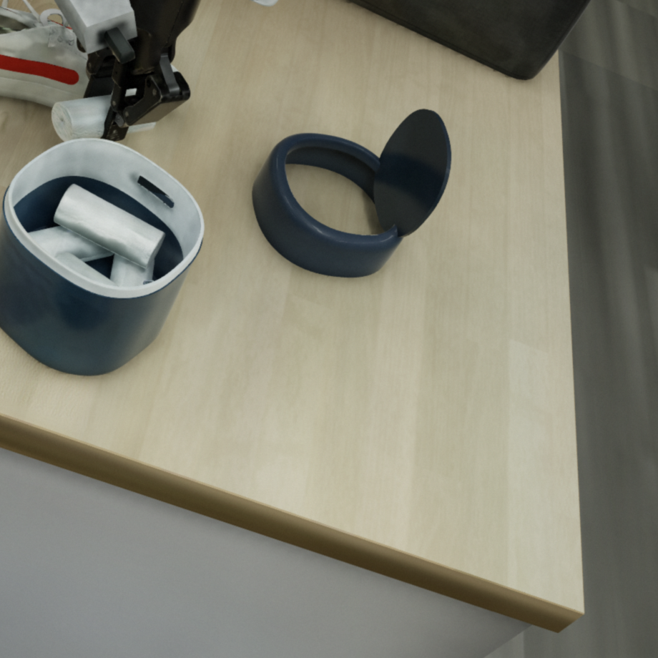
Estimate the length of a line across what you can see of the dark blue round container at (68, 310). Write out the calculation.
Physical size ~ 17.1 cm
Edge pixels: (36, 359), (135, 151)
Apparent size = sqrt((135 - 36)**2 + (359 - 151)**2) = 230 px
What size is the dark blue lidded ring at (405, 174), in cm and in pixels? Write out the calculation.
Physical size ~ 16.8 cm
Edge pixels: (256, 219), (447, 181)
Apparent size = sqrt((447 - 256)**2 + (219 - 181)**2) = 195 px
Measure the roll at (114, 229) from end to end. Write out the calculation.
Physical size ~ 8.1 cm
Edge pixels: (60, 201), (157, 251)
Apparent size = sqrt((157 - 60)**2 + (251 - 201)**2) = 109 px
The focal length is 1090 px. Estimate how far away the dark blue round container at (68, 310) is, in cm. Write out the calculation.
Distance = focal length * physical size / apparent size = 1090 * 17.1 / 230 = 81.0 cm
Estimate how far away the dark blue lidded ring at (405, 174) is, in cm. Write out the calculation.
Distance = focal length * physical size / apparent size = 1090 * 16.8 / 195 = 93.9 cm
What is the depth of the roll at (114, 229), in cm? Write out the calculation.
Distance = focal length * physical size / apparent size = 1090 * 8.1 / 109 = 81.0 cm
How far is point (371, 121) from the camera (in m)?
1.111
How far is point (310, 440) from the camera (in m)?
0.838
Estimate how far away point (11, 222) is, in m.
0.729
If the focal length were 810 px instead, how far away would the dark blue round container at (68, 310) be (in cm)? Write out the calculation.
Distance = focal length * physical size / apparent size = 810 * 17.1 / 230 = 60.2 cm
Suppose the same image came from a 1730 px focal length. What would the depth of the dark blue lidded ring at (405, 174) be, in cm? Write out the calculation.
Distance = focal length * physical size / apparent size = 1730 * 16.8 / 195 = 149.0 cm
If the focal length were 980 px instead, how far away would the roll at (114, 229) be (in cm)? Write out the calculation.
Distance = focal length * physical size / apparent size = 980 * 8.1 / 109 = 72.8 cm
